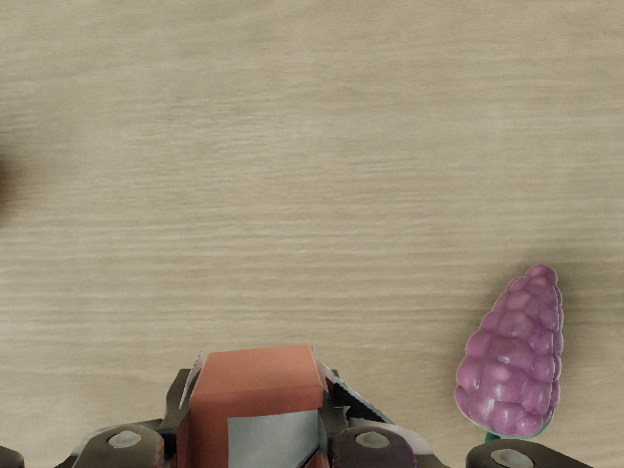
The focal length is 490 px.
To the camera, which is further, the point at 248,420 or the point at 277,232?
the point at 277,232

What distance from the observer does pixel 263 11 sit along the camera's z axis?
0.772 ft

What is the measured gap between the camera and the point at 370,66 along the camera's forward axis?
24.0 cm

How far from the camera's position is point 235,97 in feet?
0.772

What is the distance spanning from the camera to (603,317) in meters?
0.253

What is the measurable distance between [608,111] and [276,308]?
0.611 feet

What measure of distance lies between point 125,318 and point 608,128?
0.829 ft

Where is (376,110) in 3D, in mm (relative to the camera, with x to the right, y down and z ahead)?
(30, -59, 241)

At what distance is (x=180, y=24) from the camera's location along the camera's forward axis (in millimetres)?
232

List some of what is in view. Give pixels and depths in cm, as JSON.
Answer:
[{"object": "purple toy", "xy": [505, 406], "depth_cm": 20.3}]

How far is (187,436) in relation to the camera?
0.087 m

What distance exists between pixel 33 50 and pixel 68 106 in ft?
0.101

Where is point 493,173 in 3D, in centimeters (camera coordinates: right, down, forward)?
(8.7, -2.9, 24.6)

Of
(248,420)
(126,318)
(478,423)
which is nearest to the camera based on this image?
(248,420)

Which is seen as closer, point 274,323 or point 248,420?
point 248,420

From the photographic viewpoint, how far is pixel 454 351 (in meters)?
0.248

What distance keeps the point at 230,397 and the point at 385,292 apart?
0.533 ft

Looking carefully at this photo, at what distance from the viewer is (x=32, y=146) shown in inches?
9.00
